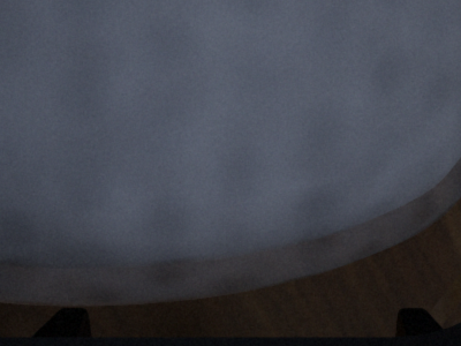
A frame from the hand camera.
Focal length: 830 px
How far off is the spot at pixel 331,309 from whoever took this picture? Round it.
roughly 0.30 meters
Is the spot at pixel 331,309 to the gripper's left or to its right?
right
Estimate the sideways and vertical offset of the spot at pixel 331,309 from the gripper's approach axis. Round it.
right 0.03 meters; down 0.10 meters
